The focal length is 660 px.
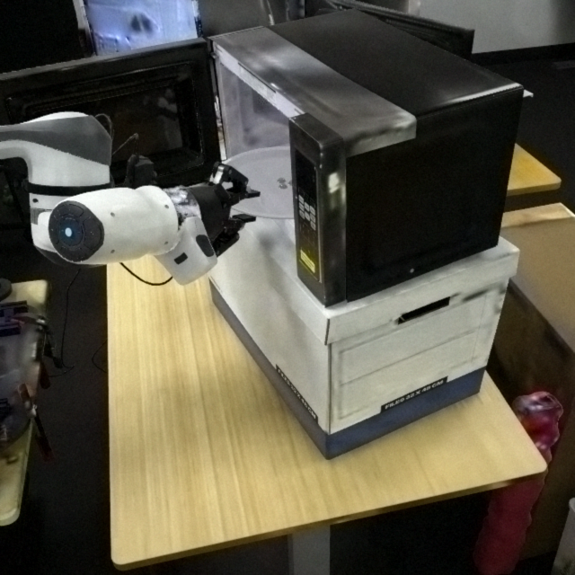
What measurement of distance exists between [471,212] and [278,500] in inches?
20.84

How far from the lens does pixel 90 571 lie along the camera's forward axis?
179.3 centimetres

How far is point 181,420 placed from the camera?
3.836 ft

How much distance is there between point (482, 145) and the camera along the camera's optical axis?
2.819 feet

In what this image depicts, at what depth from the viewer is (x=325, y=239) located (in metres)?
0.83

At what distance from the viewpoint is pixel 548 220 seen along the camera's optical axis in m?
1.79

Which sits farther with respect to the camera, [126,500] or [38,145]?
[126,500]

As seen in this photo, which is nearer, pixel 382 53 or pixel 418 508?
pixel 382 53

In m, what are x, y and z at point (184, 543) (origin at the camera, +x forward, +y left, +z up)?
(0.979, 0.153, -0.381)

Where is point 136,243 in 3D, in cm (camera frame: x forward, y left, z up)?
(76.4, 17.6, 5.1)

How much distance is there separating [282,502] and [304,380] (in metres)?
0.19

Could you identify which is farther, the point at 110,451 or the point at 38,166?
the point at 110,451

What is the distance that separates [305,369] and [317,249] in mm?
260

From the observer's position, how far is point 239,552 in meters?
1.82

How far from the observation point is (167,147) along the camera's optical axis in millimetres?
1142

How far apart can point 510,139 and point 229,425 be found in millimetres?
657

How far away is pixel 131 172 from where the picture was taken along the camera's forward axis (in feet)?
2.93
